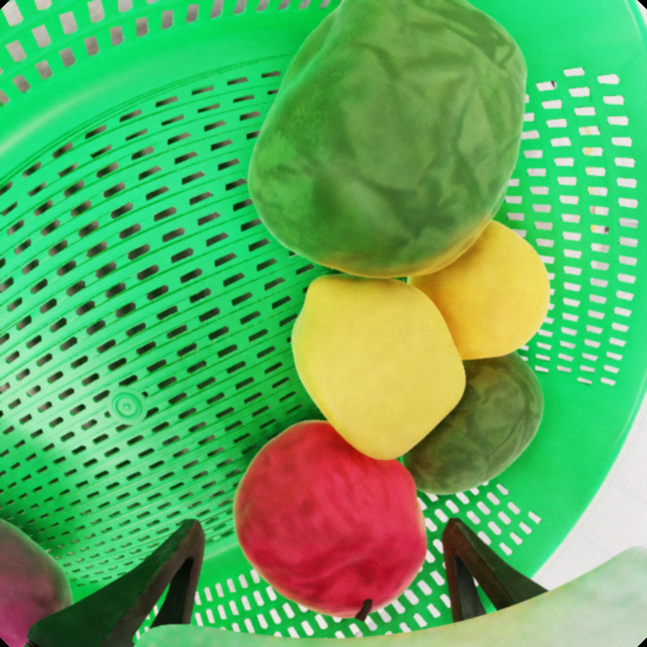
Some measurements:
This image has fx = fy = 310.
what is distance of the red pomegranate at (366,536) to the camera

7.4 centimeters

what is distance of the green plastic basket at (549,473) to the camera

11.7 centimeters

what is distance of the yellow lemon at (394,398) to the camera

8.4 centimeters

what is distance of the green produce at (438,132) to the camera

5.0 centimeters

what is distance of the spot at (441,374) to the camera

9.0 centimeters

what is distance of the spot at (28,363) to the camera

6.9 centimeters

